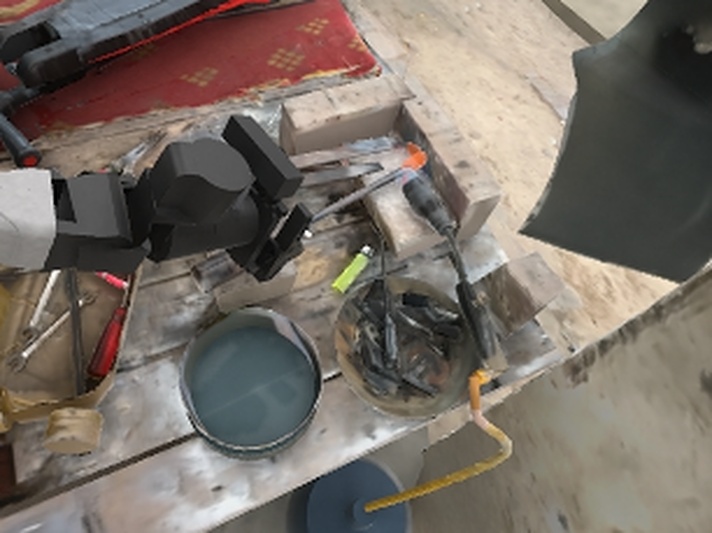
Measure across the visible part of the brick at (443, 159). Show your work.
Real size ≈ 21.5 cm
Edge pixels: (406, 100), (484, 223)
Size in pixels = √((484 - 406)² + (223 - 100)²) = 146 px
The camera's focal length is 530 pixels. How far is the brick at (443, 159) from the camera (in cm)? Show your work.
Depth = focal length × real size / size in pixels = 530 × 21.5 / 146 = 78.0 cm
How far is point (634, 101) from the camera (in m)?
0.71
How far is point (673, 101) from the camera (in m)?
0.67
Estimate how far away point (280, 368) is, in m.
0.61
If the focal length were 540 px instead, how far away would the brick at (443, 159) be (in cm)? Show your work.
Depth = focal length × real size / size in pixels = 540 × 21.5 / 146 = 79.5 cm
